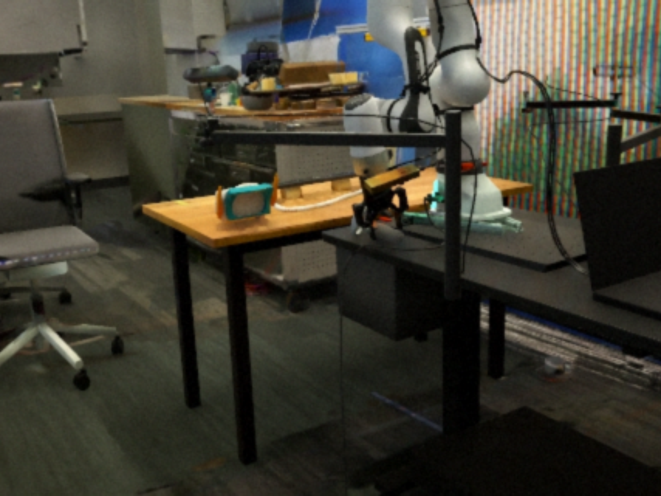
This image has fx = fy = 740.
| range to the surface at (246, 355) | 2.17 metres |
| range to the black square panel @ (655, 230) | 1.52 metres |
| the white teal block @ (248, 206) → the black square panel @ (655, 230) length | 1.10 metres |
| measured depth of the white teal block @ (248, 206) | 2.14 metres |
